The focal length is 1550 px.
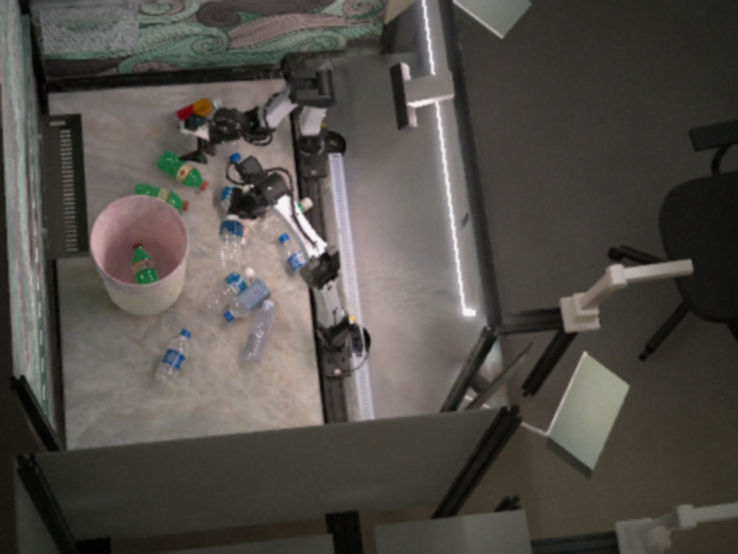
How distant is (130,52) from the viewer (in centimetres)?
455.7

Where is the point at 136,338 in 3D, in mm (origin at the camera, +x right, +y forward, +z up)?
(-649, 4332, -171)

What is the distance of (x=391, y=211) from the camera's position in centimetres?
453.1

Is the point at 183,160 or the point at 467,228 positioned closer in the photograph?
the point at 467,228

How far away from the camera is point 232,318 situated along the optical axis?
4338 millimetres

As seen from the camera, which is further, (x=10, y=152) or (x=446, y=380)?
(x=446, y=380)

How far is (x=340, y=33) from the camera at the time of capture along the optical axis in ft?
15.144

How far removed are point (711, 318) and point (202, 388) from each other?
1.627 m

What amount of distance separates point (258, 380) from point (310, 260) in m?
0.510

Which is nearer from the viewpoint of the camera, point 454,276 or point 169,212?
point 169,212

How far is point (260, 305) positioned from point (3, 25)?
1.100m

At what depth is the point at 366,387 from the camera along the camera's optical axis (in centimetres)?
433.9

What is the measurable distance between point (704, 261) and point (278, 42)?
1493 millimetres

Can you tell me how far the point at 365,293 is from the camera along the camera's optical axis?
14.552 feet

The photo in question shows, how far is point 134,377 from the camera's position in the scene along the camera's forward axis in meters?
4.293

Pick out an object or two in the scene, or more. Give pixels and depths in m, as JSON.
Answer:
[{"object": "clear plastic bottle", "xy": [179, 351], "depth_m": 4.272}, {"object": "green plastic bottle", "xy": [182, 172], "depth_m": 4.452}]

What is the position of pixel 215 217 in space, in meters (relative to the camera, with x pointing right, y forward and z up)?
(-0.443, 4.478, 0.172)

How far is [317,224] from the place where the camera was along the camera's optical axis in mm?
4497
